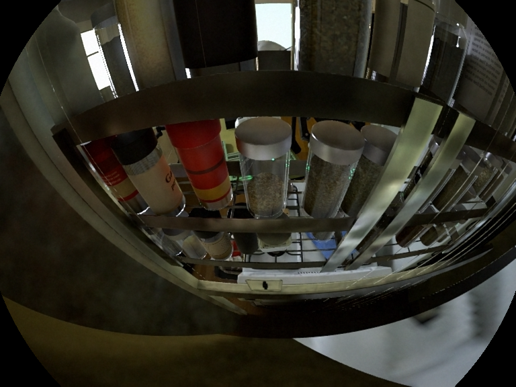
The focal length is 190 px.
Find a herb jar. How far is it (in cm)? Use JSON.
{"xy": [256, 138], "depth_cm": 12.5}
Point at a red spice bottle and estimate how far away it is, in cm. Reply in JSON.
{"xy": [195, 140], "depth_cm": 13.1}
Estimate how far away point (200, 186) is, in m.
0.17
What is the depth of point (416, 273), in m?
0.40
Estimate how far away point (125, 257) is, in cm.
26.7
